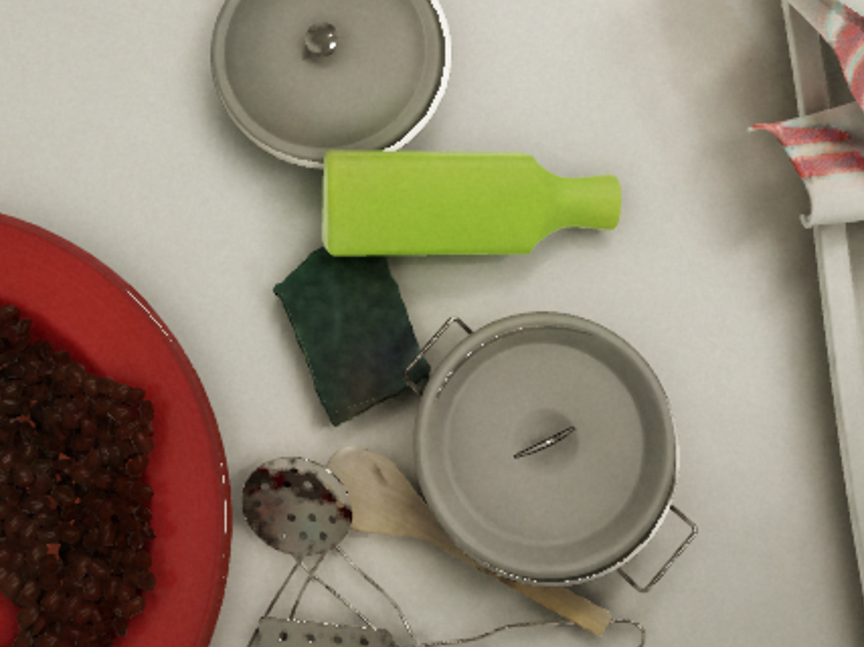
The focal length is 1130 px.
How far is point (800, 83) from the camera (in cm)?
45.7
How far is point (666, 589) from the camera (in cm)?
45.6
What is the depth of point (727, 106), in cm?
48.9
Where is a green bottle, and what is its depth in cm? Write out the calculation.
Pixel: (403, 193)
Opposite edges: (324, 202), (620, 202)
Size in the image = 620 − 324 = 296 px
Physical size ≈ 12.1 cm
Depth = focal length × physical size ÷ size in the image = 1130 × 12.1 ÷ 296 = 46.2 cm
